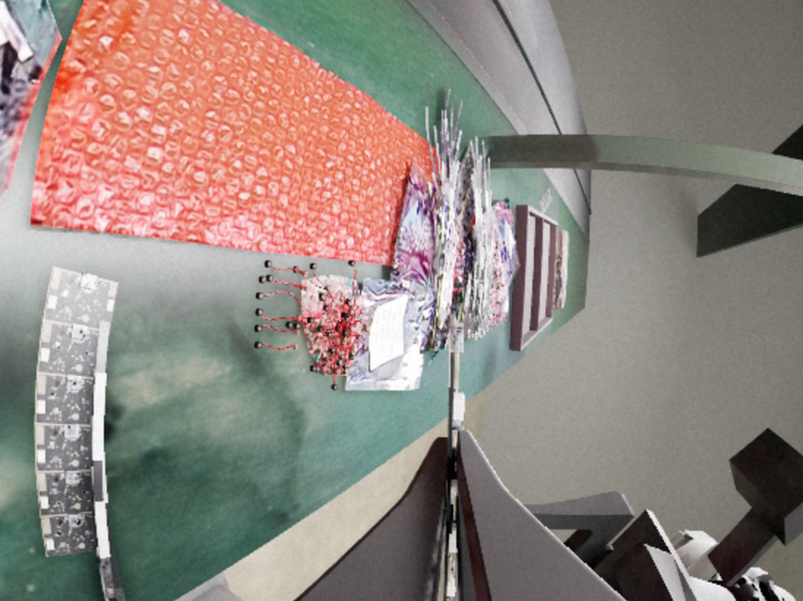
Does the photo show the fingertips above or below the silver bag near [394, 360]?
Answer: In the photo, the fingertips are below the silver bag near [394, 360].
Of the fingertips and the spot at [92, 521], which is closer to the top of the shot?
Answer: The fingertips are closer to the top edge than the spot at [92, 521].
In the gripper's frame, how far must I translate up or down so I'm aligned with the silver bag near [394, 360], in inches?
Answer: Move 4.5 inches down.
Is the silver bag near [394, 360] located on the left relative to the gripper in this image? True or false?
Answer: True.
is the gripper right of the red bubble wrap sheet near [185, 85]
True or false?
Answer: True.
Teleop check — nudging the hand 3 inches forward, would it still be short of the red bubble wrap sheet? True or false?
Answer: True.
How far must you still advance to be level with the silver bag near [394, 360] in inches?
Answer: Estimated 9.1 inches.
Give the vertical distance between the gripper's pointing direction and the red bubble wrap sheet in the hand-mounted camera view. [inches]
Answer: It's 4.9 inches up.
